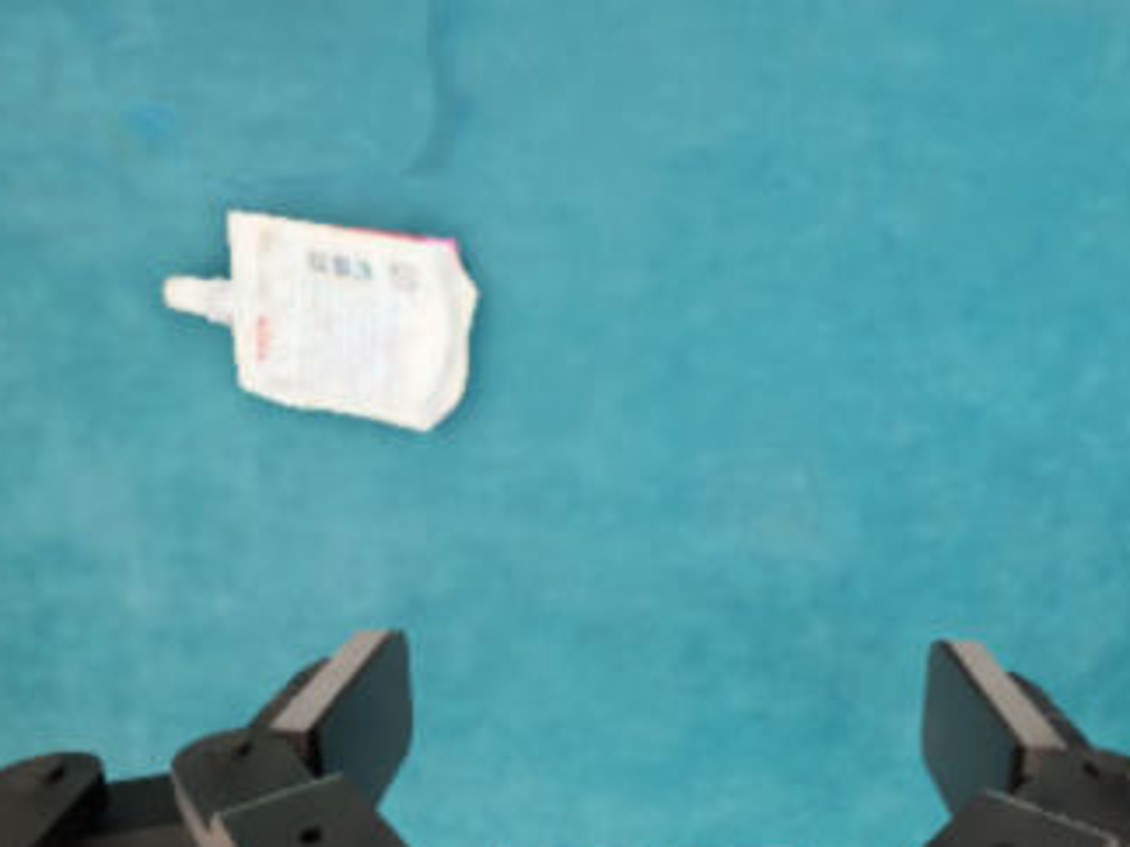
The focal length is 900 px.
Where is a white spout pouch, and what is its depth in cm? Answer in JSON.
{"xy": [362, 313], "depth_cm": 38.8}
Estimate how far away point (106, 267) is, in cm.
41.6
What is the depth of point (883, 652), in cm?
44.8
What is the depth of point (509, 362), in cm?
41.8
